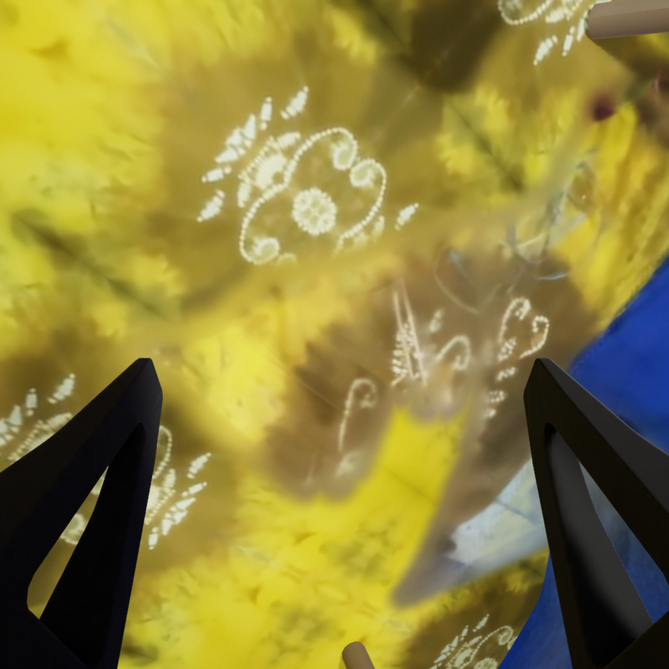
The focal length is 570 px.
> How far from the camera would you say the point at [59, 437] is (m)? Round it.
Roughly 0.10 meters from the viewpoint.
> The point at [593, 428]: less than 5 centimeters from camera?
no
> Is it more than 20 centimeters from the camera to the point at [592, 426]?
no
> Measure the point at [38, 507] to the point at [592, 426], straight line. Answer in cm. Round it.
Just about 9 centimeters.
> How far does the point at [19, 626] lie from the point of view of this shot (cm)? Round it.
8 centimeters, roughly.
